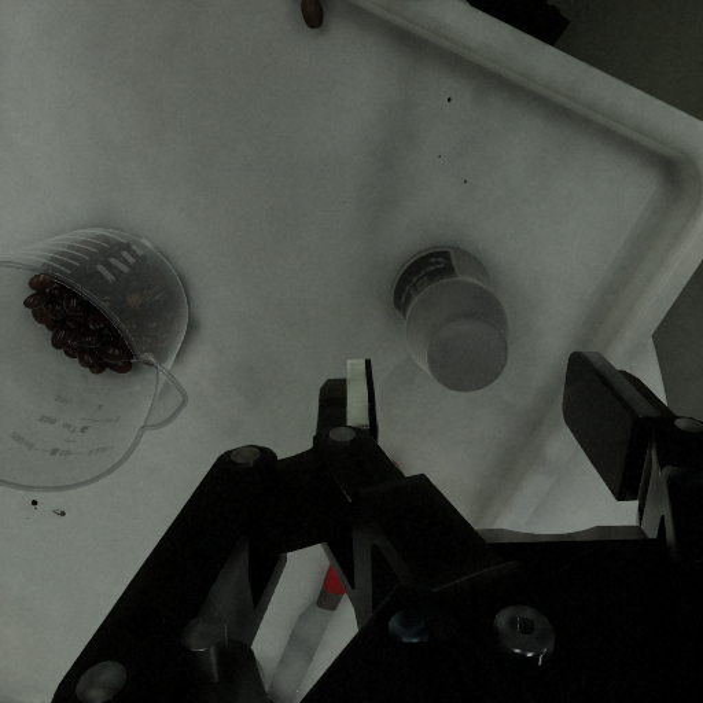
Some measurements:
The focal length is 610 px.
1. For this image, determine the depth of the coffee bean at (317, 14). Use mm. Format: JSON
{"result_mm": 223}
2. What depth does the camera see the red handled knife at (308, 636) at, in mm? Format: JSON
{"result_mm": 347}
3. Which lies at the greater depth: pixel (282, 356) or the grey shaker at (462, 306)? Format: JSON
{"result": "pixel (282, 356)"}
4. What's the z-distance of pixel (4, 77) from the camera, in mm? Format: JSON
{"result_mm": 236}
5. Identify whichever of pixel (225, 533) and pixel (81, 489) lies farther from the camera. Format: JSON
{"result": "pixel (81, 489)"}
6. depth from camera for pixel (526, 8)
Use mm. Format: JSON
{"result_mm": 810}
